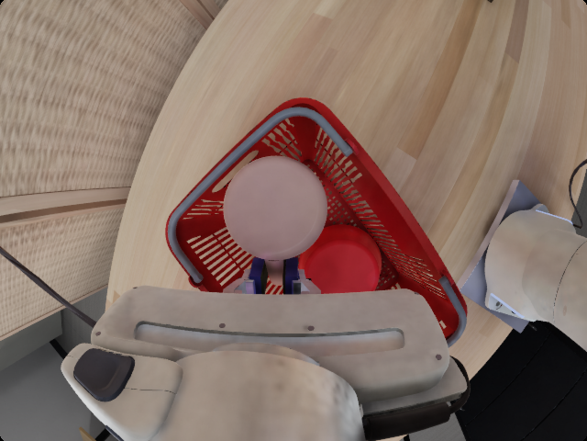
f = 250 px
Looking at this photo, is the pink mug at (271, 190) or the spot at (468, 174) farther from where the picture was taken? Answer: It's the spot at (468, 174).
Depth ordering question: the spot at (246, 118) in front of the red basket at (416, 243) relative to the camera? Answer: no
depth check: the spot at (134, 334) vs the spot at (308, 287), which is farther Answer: the spot at (308, 287)
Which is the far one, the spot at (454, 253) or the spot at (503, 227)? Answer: The spot at (454, 253) lies farther out.
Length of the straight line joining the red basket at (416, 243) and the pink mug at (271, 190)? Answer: Approximately 13.3 centimeters.
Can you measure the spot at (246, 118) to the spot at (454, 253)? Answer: Estimated: 36.9 centimeters.
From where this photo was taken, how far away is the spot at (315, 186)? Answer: Somewhere near 18.0 centimeters.
